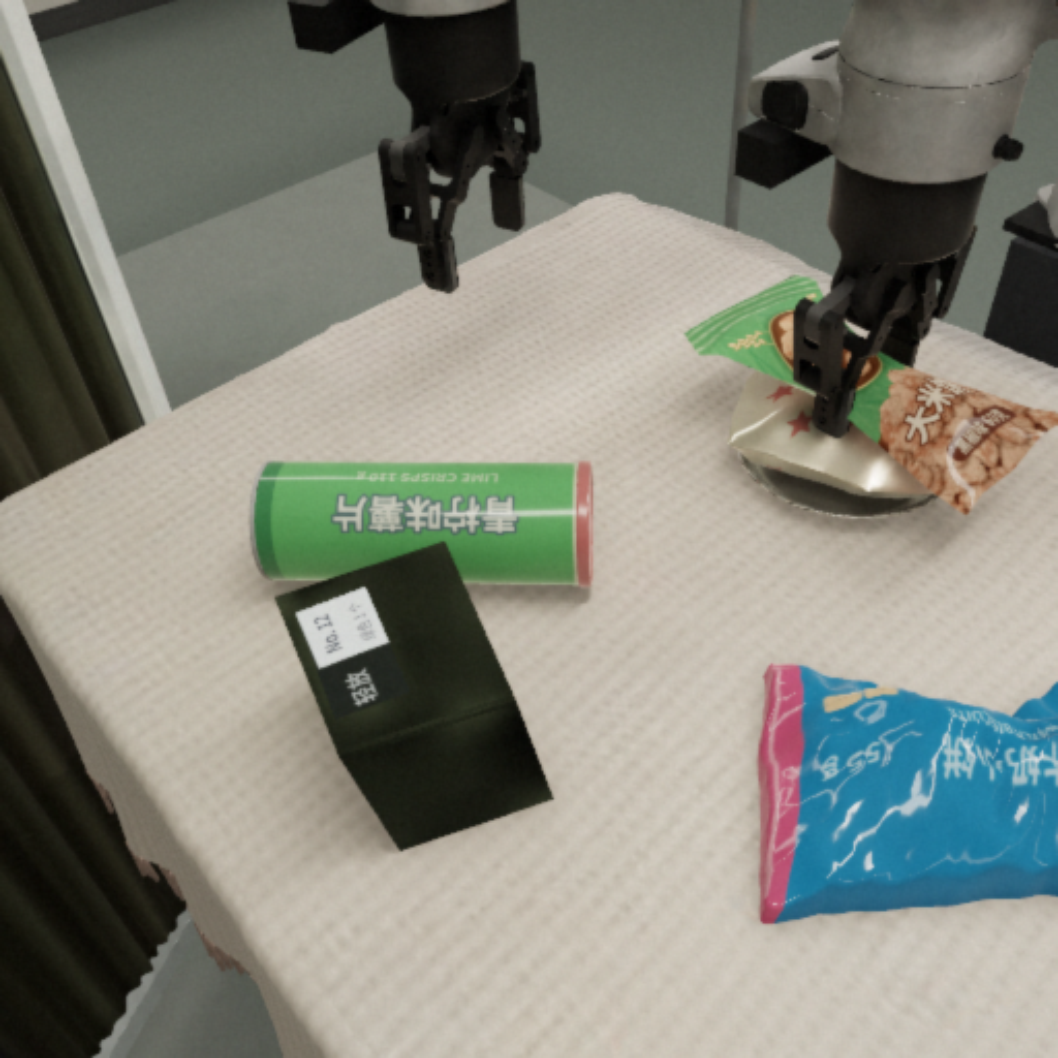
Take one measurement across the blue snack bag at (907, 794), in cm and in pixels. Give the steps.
Actual size: about 9.9 cm
Endpoints: (907, 690), (907, 908)
Apparent size = 908 - 690 = 218 px
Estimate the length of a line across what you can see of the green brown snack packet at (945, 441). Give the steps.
Actual size: about 9.5 cm
Endpoints: (851, 409), (1016, 465)
Apparent size = sqrt((1016 - 851)^2 + (465 - 409)^2) = 174 px
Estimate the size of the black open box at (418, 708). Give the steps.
Actual size: about 13.5 cm
Endpoints: (362, 568), (467, 828)
Apparent size = sqrt((467 - 362)^2 + (828 - 568)^2) = 280 px
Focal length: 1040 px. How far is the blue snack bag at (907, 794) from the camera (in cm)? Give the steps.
Distance = focal length * actual size / apparent size = 1040 * 9.9 / 218 = 47.2 cm
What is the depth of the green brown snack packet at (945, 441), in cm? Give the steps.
Distance = focal length * actual size / apparent size = 1040 * 9.5 / 174 = 56.8 cm
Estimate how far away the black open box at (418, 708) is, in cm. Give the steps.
Distance = focal length * actual size / apparent size = 1040 * 13.5 / 280 = 50.1 cm
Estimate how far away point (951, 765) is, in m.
0.463
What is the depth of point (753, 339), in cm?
64.6
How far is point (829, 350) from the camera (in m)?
0.553
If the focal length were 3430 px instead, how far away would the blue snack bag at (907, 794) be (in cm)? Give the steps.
Distance = focal length * actual size / apparent size = 3430 * 9.9 / 218 = 155.8 cm
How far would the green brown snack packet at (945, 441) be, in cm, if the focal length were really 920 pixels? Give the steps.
Distance = focal length * actual size / apparent size = 920 * 9.5 / 174 = 50.2 cm
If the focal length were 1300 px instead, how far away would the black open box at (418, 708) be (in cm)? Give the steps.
Distance = focal length * actual size / apparent size = 1300 * 13.5 / 280 = 62.7 cm
